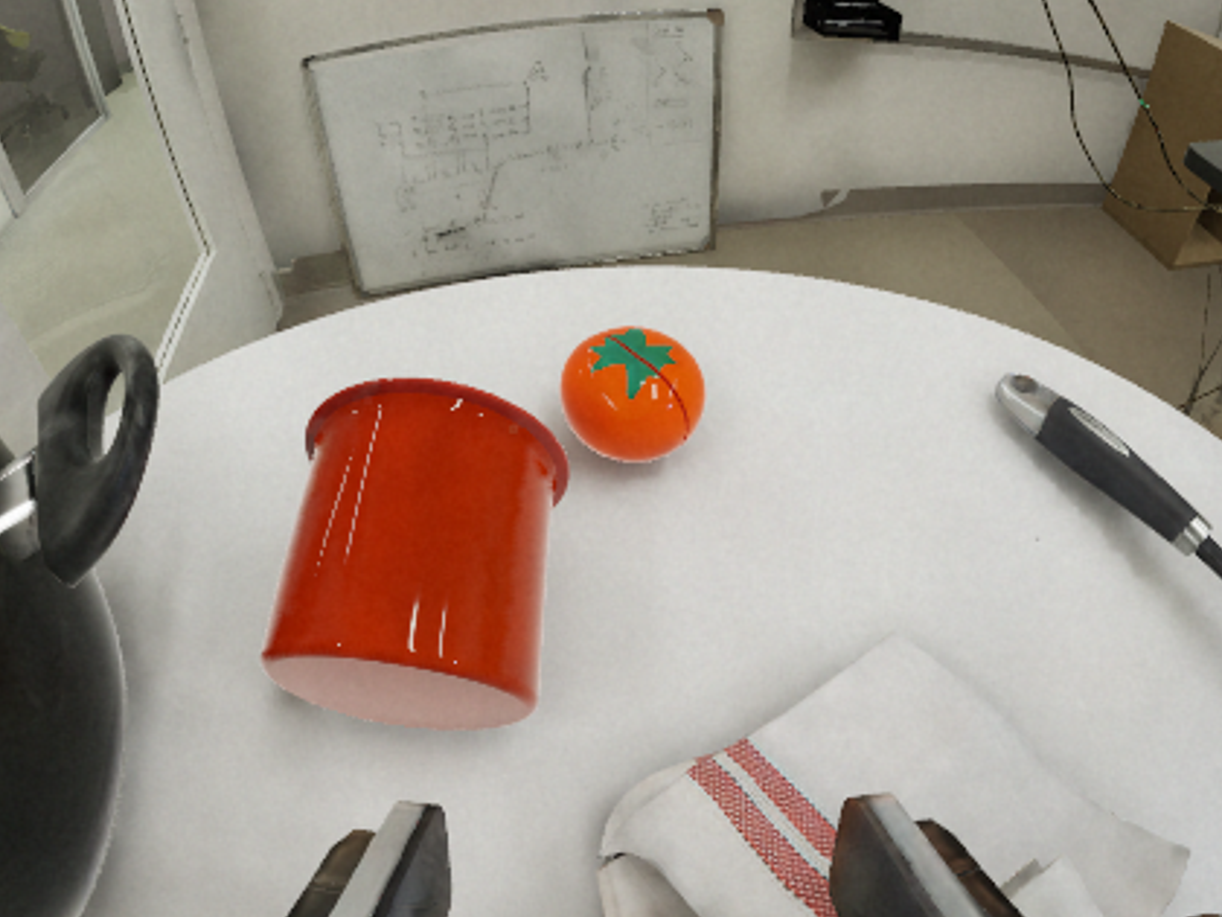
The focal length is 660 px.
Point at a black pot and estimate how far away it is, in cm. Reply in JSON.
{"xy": [24, 816], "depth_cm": 10.2}
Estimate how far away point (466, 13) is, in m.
1.178
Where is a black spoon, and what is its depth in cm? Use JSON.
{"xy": [1048, 420], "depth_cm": 25.8}
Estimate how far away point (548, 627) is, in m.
0.221
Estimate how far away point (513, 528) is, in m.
0.175
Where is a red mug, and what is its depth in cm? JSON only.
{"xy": [437, 525], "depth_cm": 16.0}
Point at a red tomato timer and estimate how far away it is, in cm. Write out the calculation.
Pixel: (627, 417)
Opposite edges: (559, 394), (706, 394)
Apparent span = 706 - 559 = 147 px
Real span ≈ 5.7 cm
Depth = focal length × real span / apparent span = 660 × 5.7 / 147 = 25.6 cm
